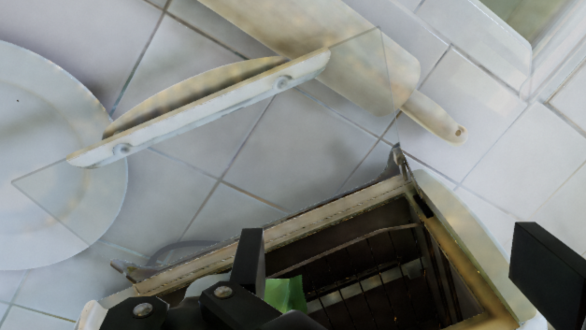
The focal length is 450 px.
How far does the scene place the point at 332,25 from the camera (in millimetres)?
318

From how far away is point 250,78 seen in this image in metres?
0.303

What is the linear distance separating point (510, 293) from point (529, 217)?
0.262 metres

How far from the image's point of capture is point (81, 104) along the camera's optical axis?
345 millimetres

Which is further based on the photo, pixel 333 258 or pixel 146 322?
pixel 333 258

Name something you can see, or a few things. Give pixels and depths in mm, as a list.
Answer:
- oven rack (416, 224): 394 mm

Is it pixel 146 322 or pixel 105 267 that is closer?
pixel 146 322

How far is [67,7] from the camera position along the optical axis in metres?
0.330

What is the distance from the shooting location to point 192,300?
11.8 cm

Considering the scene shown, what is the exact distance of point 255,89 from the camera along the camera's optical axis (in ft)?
1.000

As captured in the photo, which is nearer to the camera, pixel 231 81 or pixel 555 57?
pixel 231 81

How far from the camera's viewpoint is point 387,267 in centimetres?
47.6

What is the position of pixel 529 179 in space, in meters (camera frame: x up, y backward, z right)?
(-0.016, -0.494, 0.255)

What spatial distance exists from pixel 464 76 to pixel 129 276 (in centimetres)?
35.9

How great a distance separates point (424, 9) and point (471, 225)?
181mm

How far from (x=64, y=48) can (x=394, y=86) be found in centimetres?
25.6

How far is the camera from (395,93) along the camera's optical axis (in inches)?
13.80

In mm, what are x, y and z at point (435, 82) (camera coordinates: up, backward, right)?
(75, -416, 131)
